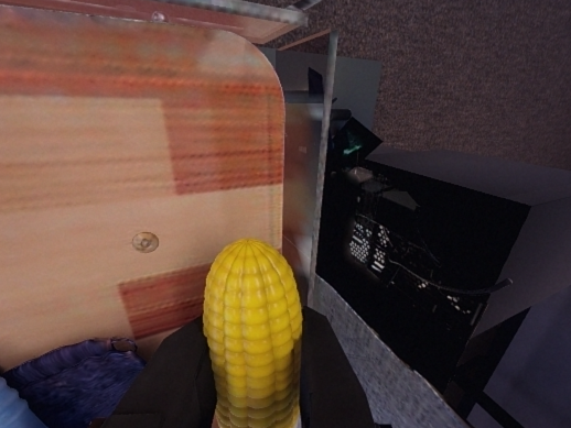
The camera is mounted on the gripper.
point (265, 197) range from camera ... 105 millimetres
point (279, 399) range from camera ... 76 millimetres
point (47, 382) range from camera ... 88 millimetres
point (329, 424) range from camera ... 50 millimetres
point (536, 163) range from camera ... 1232 millimetres
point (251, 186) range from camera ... 101 millimetres
